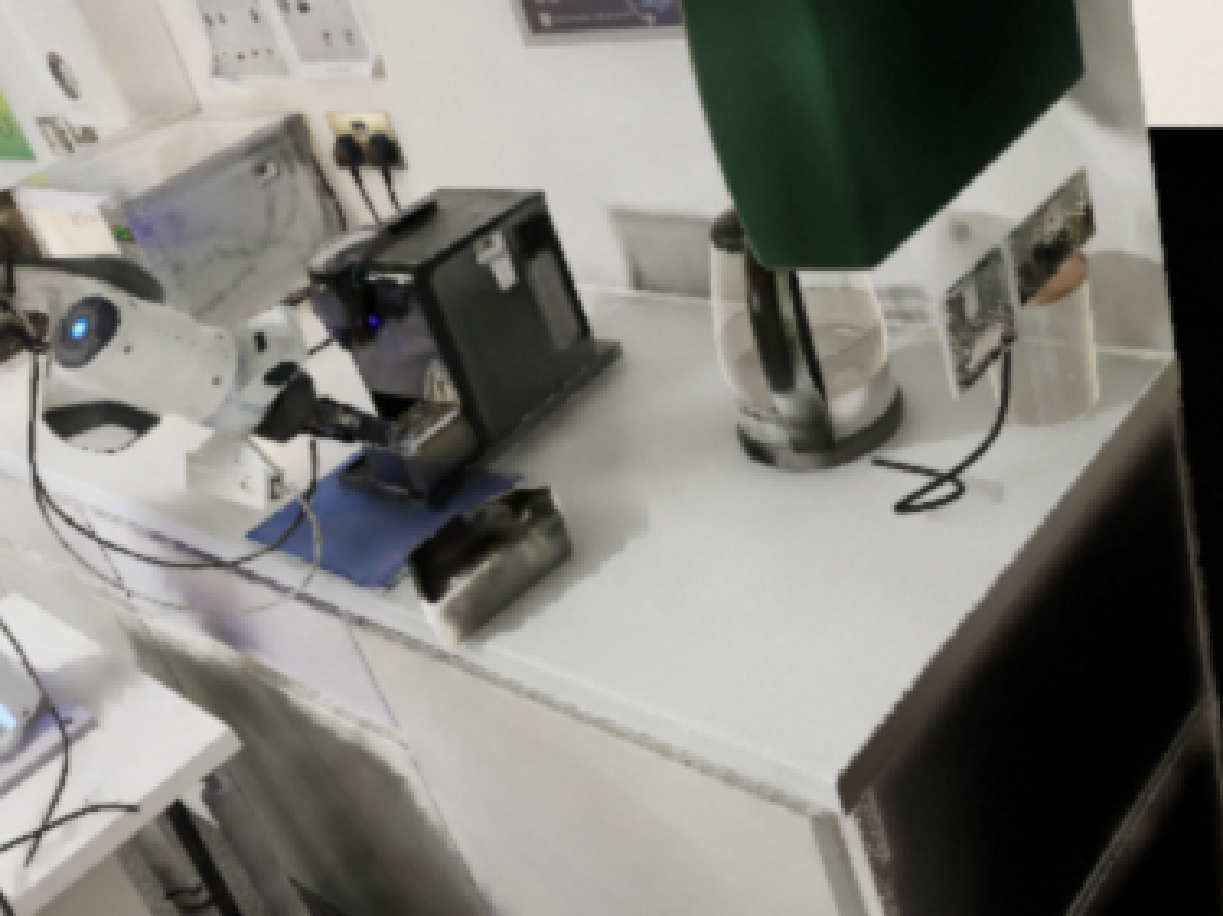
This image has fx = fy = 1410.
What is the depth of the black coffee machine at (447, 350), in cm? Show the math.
True size: about 27.8 cm
Edges: (382, 222), (501, 455)
Size in the image = sqrt((501 - 382)^2 + (455 - 222)^2) = 262 px
Distance = focal length * true size / size in the image = 1410 * 27.8 / 262 = 149.6 cm
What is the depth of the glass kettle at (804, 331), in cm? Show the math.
True size: about 15.4 cm
Edges: (717, 350), (882, 316)
Size in the image = sqrt((882 - 717)^2 + (350 - 316)^2) = 168 px
Distance = focal length * true size / size in the image = 1410 * 15.4 / 168 = 129.2 cm
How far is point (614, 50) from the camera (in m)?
1.569
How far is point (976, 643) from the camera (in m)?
1.101
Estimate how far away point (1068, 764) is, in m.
1.260
